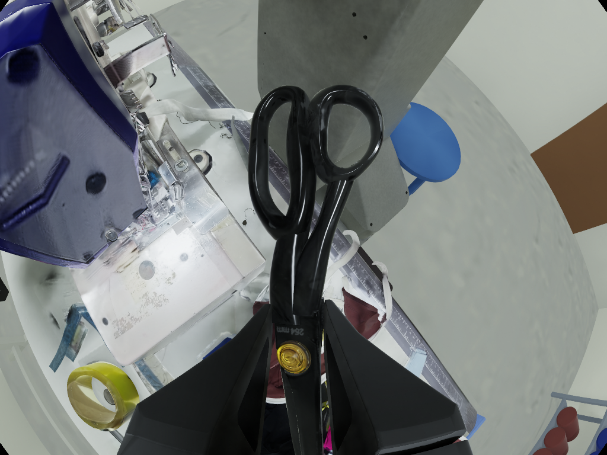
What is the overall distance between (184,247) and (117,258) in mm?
75

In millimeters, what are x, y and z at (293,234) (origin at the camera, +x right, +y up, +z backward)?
(-5, -3, -113)

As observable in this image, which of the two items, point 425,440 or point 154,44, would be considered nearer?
point 425,440

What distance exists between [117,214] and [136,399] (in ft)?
0.98

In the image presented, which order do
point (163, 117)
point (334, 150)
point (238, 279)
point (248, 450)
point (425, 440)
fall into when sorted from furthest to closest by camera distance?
point (334, 150) → point (163, 117) → point (238, 279) → point (248, 450) → point (425, 440)

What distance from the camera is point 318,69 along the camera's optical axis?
0.759 ft

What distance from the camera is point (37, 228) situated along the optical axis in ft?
0.23

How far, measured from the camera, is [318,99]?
0.12 meters

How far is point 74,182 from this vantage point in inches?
2.95

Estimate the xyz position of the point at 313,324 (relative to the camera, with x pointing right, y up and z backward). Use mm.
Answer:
(4, -42, -105)

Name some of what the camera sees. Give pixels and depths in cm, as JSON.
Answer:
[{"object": "yellow tape roll", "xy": [81, 401], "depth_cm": 20.0}, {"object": "black scissors", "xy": [286, 280], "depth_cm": 11.0}, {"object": "blue bent strip", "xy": [67, 348], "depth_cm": 24.2}]

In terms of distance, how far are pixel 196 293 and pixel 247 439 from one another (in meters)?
0.15

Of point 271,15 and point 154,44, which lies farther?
point 271,15

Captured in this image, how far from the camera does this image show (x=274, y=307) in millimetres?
111

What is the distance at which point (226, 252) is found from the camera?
0.22 metres

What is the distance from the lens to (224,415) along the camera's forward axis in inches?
1.67

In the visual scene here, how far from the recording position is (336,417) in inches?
2.96

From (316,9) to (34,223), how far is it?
25.4 cm
